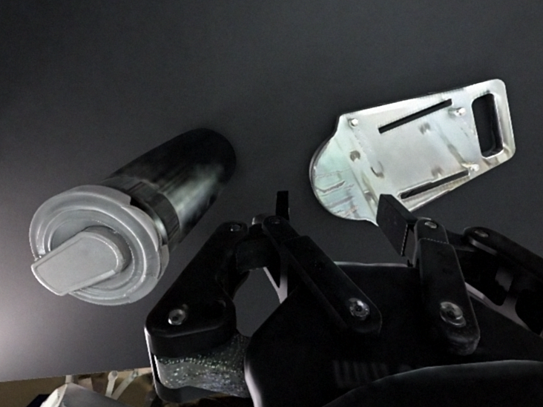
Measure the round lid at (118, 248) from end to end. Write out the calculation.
Physical size ≈ 8.9 cm
Edge pixels: (29, 228), (168, 260)
Size in the image = √((168 − 29)² + (260 − 228)²) = 143 px
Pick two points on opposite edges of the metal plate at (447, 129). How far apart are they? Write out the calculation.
Physical size ≈ 28.1 cm
Edge pixels: (310, 180), (512, 134)
Size in the image = √((512 − 310)² + (180 − 134)²) = 207 px
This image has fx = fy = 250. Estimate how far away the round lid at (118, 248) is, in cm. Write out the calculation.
Depth = focal length × physical size ÷ size in the image = 250 × 8.9 ÷ 143 = 15.6 cm
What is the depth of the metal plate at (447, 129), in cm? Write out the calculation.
Depth = focal length × physical size ÷ size in the image = 250 × 28.1 ÷ 207 = 33.9 cm
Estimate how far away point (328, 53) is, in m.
0.334
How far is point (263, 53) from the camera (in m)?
0.337
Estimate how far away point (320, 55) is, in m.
0.336
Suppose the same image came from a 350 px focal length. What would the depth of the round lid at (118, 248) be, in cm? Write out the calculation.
Depth = focal length × physical size ÷ size in the image = 350 × 8.9 ÷ 143 = 21.8 cm
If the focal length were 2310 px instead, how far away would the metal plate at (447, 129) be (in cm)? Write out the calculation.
Depth = focal length × physical size ÷ size in the image = 2310 × 28.1 ÷ 207 = 313.6 cm
